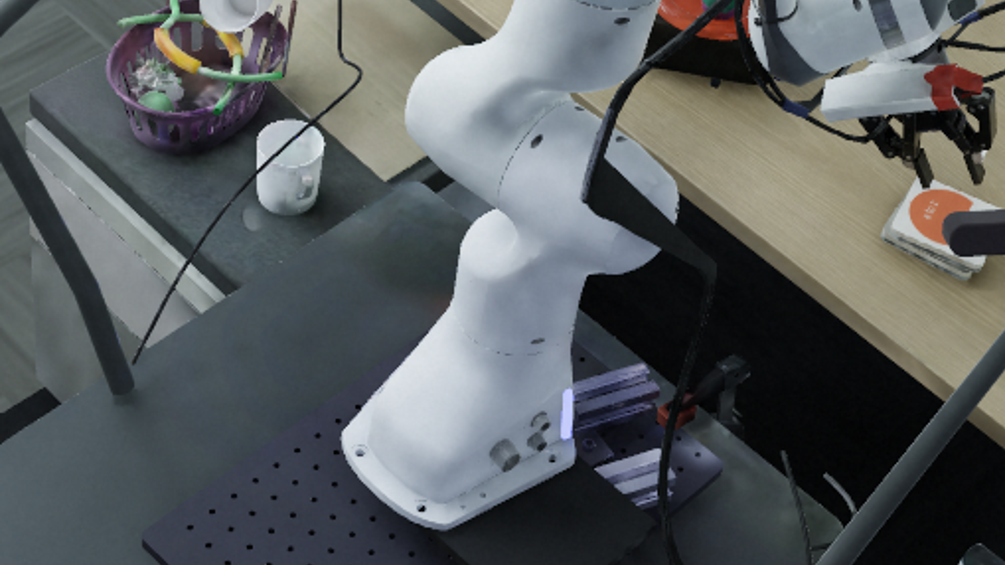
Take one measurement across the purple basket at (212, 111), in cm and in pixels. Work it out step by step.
Real size: about 16.4 cm
Opposite edges: (169, 6), (237, 130)
Size in pixels = sqrt((237 - 169)^2 + (130 - 6)^2) = 141 px
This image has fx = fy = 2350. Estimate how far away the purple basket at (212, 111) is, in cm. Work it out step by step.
Distance = focal length * real size / size in pixels = 2350 * 16.4 / 141 = 273.3 cm
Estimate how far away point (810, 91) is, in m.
2.563
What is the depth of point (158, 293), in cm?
266.0
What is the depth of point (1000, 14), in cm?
270.2
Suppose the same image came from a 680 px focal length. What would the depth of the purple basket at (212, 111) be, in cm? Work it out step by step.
Distance = focal length * real size / size in pixels = 680 * 16.4 / 141 = 79.1 cm
